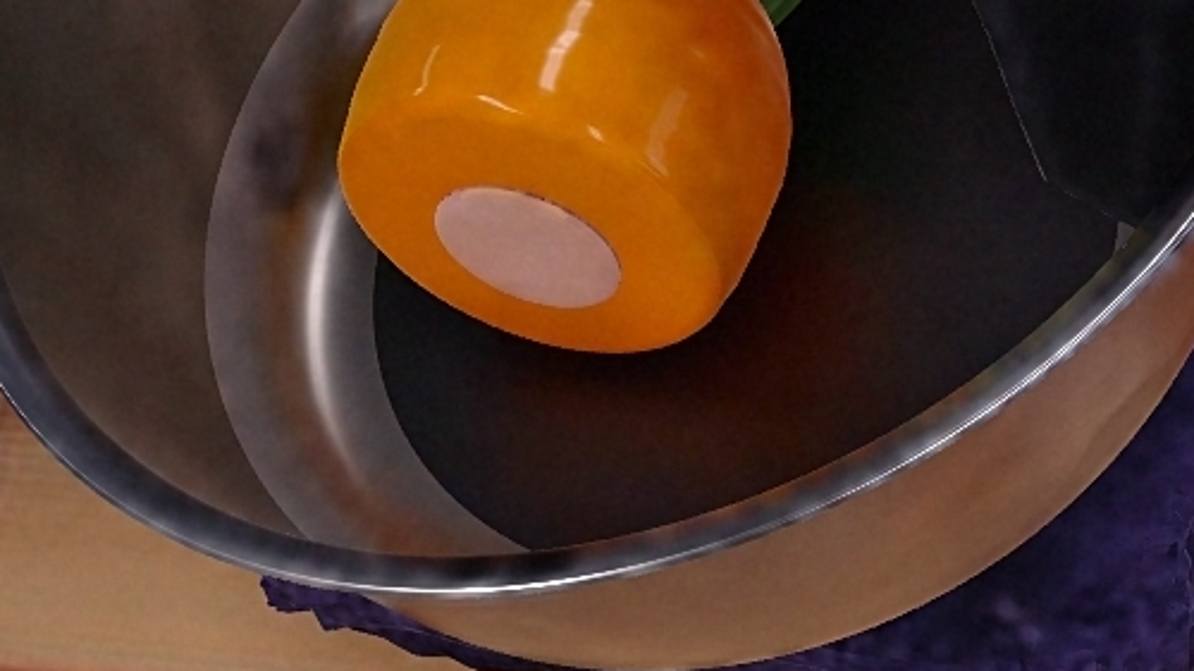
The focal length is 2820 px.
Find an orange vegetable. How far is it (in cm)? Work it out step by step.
Location: (493, 103)
Edge pixels: (376, 43), (790, 142)
Apparent span = sqrt((790 - 376)^2 + (142 - 43)^2) = 426 px
True span ≈ 3.6 cm
Distance = focal length * true span / apparent span = 2820 * 3.6 / 426 = 23.8 cm
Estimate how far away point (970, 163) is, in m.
0.26
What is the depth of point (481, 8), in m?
0.23
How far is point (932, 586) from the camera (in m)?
0.23
